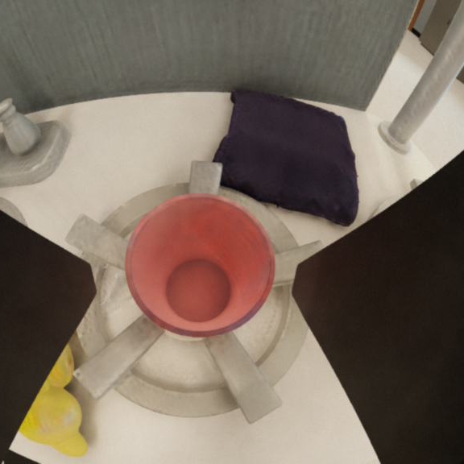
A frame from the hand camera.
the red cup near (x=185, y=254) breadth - 4.2 centimeters.
